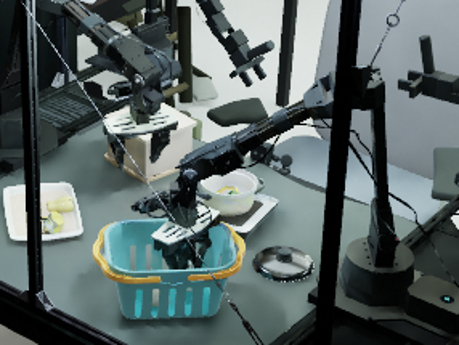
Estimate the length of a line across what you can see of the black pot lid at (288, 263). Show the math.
Physical size ≈ 11.8 cm
Edge pixels: (252, 263), (312, 263)
Size in the image = 312 - 252 = 60 px
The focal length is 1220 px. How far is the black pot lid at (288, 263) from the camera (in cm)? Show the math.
Depth = focal length * physical size / size in the image = 1220 * 11.8 / 60 = 239.9 cm
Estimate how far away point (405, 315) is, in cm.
221.0
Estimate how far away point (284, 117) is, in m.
2.08
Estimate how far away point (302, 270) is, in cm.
236.8
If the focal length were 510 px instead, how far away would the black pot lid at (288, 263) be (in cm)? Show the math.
Depth = focal length * physical size / size in the image = 510 * 11.8 / 60 = 100.3 cm
